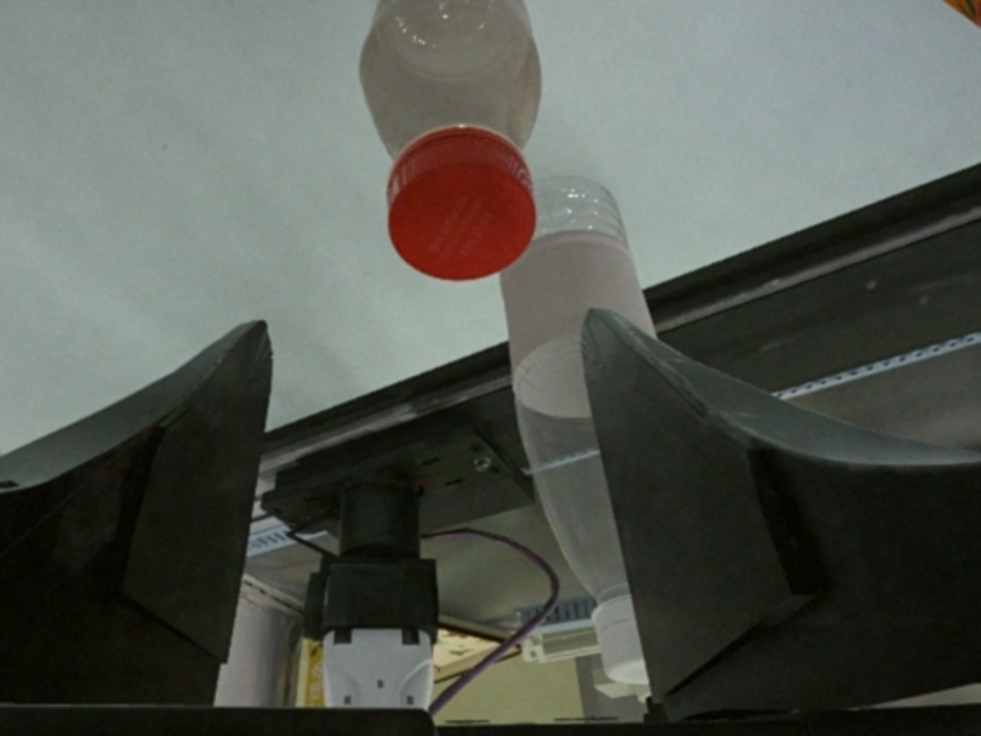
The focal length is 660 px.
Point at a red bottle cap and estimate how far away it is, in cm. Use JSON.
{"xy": [442, 221], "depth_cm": 17.2}
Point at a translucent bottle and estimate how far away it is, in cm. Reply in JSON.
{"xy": [480, 47], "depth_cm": 19.0}
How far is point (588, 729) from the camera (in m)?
0.071
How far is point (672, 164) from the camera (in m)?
0.334
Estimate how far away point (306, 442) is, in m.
0.535
